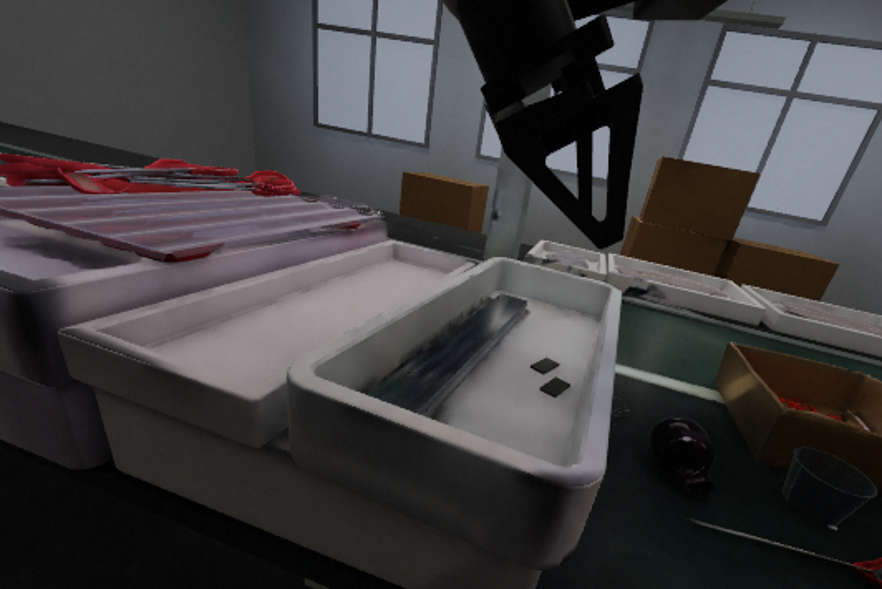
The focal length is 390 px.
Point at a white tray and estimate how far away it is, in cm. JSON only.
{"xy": [478, 468], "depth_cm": 17.5}
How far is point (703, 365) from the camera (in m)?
0.689
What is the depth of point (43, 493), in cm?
104.0
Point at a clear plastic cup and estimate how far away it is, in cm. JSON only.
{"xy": [818, 472], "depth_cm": 40.2}
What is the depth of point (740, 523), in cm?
35.3
